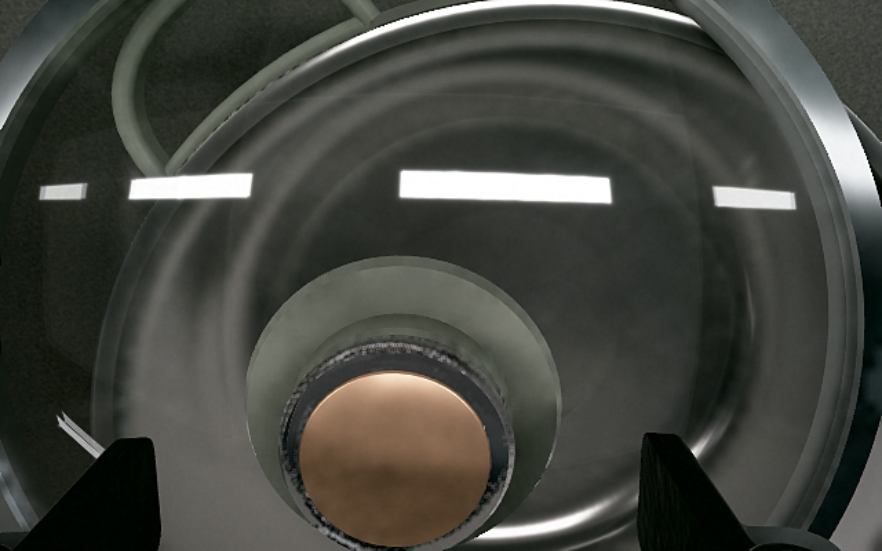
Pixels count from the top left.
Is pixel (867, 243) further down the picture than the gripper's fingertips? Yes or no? no
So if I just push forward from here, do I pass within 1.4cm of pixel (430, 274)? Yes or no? no
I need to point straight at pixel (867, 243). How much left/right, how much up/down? 11.1cm right, 3.3cm up
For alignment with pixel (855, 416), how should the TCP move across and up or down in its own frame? 11.3cm right, 1.2cm down
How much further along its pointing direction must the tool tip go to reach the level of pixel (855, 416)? 4.7cm
